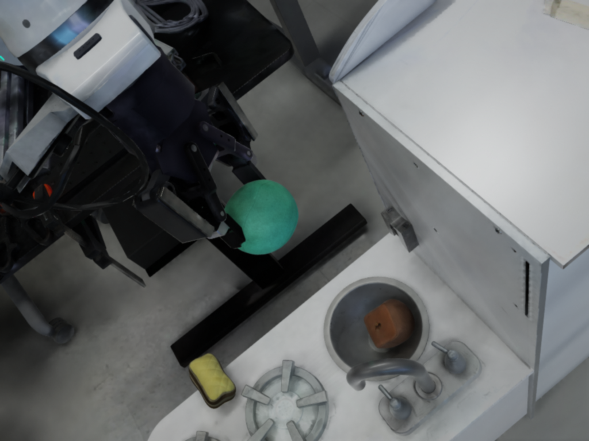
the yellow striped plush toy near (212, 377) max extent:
3.3 in
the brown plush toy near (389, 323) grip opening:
3.0 in
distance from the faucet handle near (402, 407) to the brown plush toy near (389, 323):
5.5 in
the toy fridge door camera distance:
23.6 in
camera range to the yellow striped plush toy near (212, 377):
34.3 in
